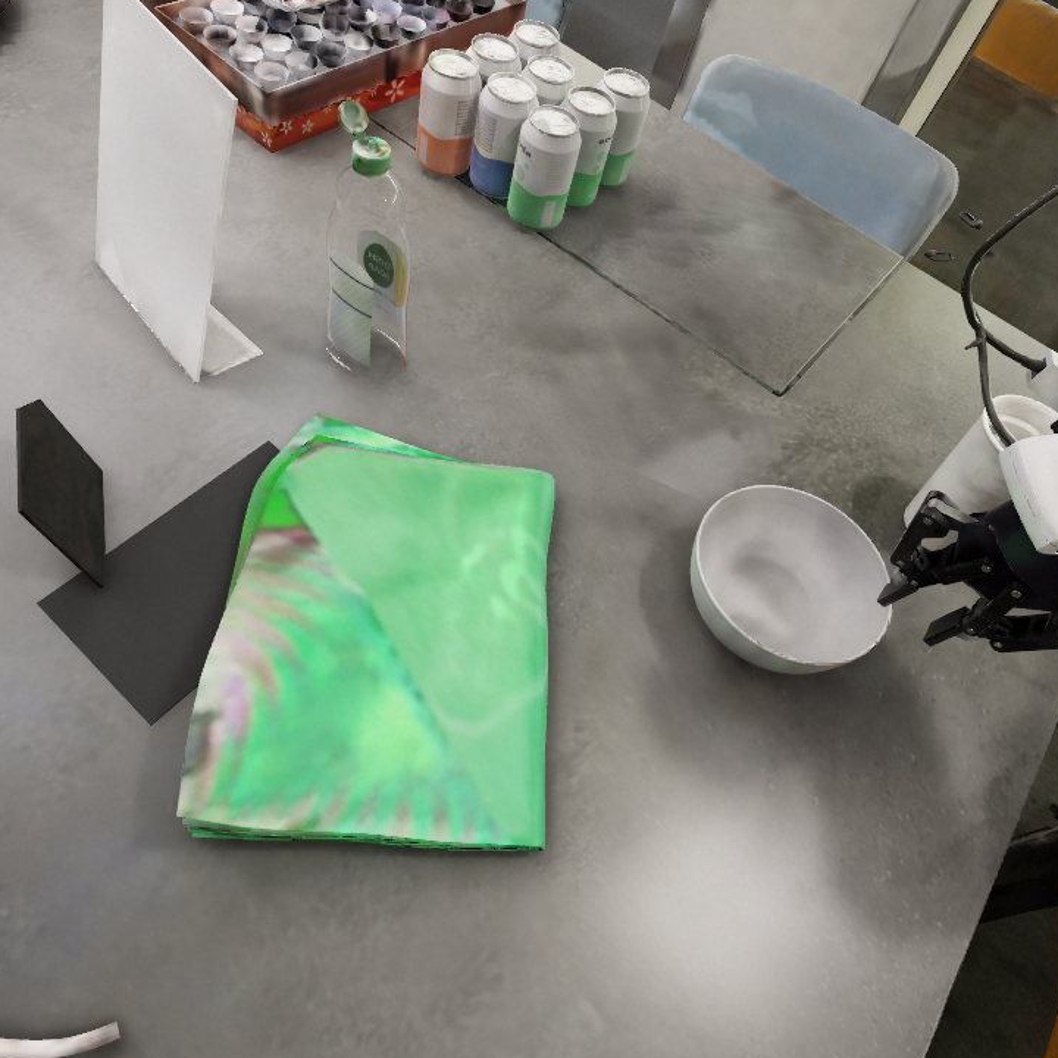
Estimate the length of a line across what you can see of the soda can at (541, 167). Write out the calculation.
True size ≈ 6.4 cm
Edges: (516, 161), (572, 175)
Size in the image = √((572 − 516)² + (175 − 161)²) = 58 px
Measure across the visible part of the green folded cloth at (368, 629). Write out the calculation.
True size ≈ 24.3 cm
Edges: (220, 622), (547, 639)
Size in the image = √((547 − 220)² + (639 − 622)²) = 327 px
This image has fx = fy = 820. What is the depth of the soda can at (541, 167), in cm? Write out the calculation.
Distance = focal length × true size / size in the image = 820 × 6.4 / 58 = 90.5 cm
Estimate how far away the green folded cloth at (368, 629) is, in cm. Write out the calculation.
Distance = focal length × true size / size in the image = 820 × 24.3 / 327 = 60.9 cm
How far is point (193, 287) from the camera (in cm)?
69.3
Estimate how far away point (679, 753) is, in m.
0.644
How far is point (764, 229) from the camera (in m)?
1.046
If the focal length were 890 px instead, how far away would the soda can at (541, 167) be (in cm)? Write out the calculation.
Distance = focal length × true size / size in the image = 890 × 6.4 / 58 = 98.2 cm
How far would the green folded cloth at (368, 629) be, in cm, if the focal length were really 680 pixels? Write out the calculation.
Distance = focal length × true size / size in the image = 680 × 24.3 / 327 = 50.5 cm
